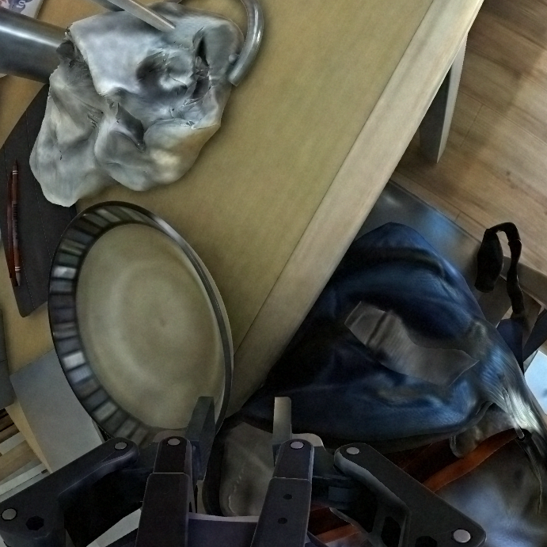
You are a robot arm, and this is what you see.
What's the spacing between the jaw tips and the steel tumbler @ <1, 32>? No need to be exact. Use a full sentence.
The separation between the fingertips and the steel tumbler @ <1, 32> measures 41 cm.

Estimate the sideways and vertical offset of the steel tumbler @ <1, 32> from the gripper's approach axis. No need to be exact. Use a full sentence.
The in-plane displacement from the gripper axis to the steel tumbler @ <1, 32> amounts to 26 cm left and 30 cm up.

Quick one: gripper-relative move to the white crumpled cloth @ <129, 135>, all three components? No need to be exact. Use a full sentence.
Expressed in the hand's own frame, the displacement to the white crumpled cloth @ <129, 135> is 9 cm left, 16 cm up and 9 cm forward.

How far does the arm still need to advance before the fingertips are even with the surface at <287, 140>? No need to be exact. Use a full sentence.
Along where the gripper points, the separation between its tips and the surface at <287, 140> is 9 cm.

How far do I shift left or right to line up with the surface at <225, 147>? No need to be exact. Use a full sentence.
The lateral move that lines the hand up with the surface at <225, 147> is 2 cm left.

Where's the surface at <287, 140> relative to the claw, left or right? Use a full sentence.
To line up with the surface at <287, 140>, the gripper must shift right.

